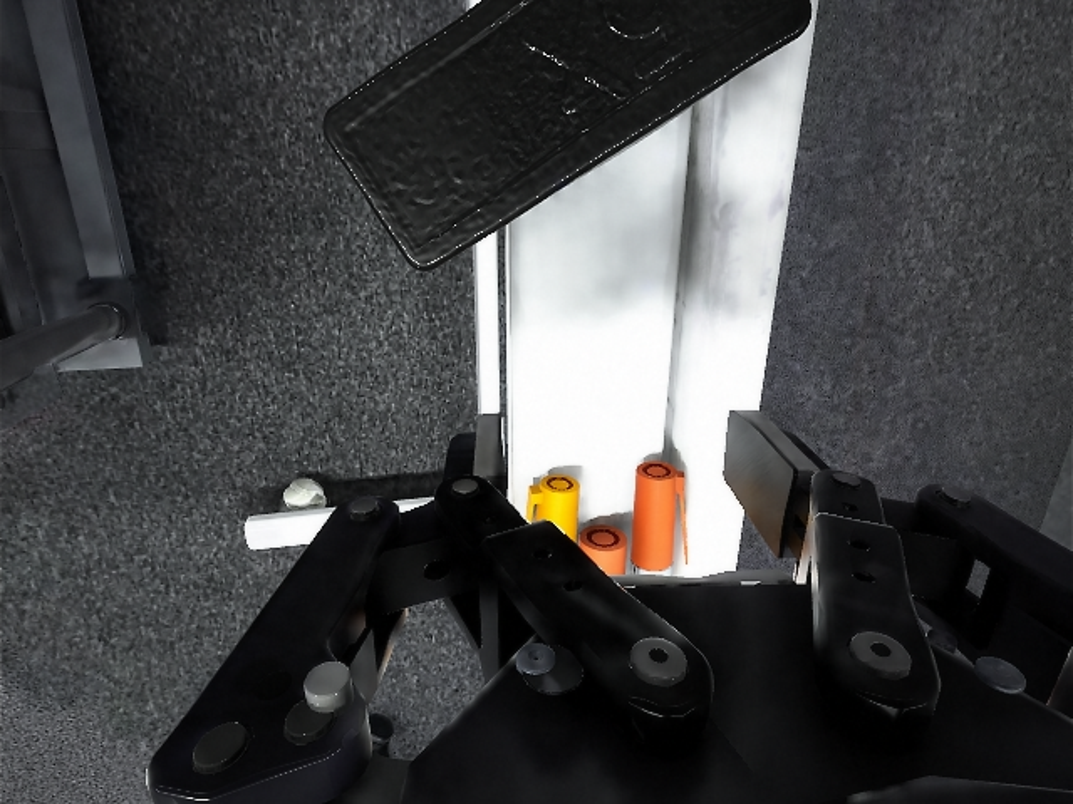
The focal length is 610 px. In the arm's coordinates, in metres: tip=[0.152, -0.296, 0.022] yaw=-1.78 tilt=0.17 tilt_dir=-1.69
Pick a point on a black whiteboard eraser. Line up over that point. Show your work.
Black whiteboard eraser: pixel (482, 116)
Going straight down, the gripper lands at: (558, 368)
Offset right in the picture ~ -0.031 m
Offset up in the picture ~ 0.082 m
Picture right, in the arm's axes = (cos(yaw), sin(yaw)) = (cos(-1.78), sin(-1.78)) = (-0.208, -0.978)
Picture up, in the arm's axes = (-sin(yaw), cos(yaw)) = (0.978, -0.208)
Move = offset right * picture right + offset up * picture up = -0.031 * (-0.208, -0.978) + 0.082 * (0.978, -0.208) = (0.087, 0.013) m
Target = tip + move = (0.152, -0.296) + (0.087, 0.013) = (0.239, -0.283) m
Length of the move = sqrt(0.087**2 + 0.013**2) = 0.088 m
Lined up to begin with (within 0.02 m)? 0.088 >= 0.02, so no
